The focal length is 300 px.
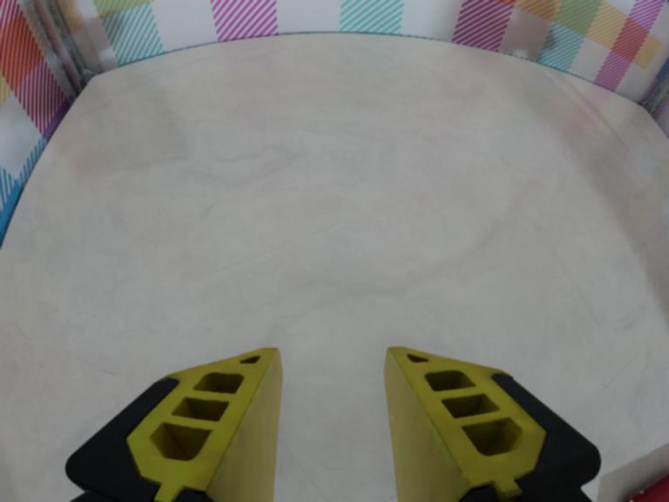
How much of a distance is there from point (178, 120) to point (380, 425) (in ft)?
0.961

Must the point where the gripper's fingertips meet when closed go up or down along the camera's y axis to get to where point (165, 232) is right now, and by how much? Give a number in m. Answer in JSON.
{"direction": "up", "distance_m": 0.048}

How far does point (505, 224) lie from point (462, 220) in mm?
38

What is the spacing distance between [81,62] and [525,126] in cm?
63.3

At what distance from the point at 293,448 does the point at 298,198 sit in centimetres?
15.5

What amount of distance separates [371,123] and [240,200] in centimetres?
12.8

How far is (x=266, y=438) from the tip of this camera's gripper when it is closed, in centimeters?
3.5

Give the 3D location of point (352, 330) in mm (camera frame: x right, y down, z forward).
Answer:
(10, 44, 166)

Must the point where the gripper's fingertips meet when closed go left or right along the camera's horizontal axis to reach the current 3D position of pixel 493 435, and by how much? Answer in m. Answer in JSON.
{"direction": "right", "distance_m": 0.032}

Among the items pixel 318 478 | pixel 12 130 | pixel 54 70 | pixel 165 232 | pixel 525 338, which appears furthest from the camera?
pixel 54 70

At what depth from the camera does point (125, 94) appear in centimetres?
27.0

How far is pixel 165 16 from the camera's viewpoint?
286 mm

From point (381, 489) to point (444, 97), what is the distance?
33.1cm

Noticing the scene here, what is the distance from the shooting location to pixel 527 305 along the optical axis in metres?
0.174

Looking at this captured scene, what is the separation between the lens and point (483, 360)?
0.158 m

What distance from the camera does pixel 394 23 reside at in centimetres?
34.6

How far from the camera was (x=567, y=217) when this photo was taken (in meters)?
0.210

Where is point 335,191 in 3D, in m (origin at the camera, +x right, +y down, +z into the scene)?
(0.001, -0.041, 0.208)

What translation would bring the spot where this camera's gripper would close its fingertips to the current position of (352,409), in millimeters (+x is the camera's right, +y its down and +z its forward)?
(10, 49, 52)

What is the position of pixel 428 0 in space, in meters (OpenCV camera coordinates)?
(0.131, -0.350, 0.310)

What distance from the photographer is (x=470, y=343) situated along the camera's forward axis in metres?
0.163

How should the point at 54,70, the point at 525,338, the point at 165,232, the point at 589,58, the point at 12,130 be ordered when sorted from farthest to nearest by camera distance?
the point at 589,58, the point at 54,70, the point at 12,130, the point at 165,232, the point at 525,338

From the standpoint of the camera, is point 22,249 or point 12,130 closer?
point 22,249

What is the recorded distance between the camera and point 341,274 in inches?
7.11

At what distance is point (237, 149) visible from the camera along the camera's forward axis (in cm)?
22.4

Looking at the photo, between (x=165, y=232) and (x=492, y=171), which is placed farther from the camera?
(x=492, y=171)

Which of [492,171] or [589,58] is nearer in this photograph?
[492,171]
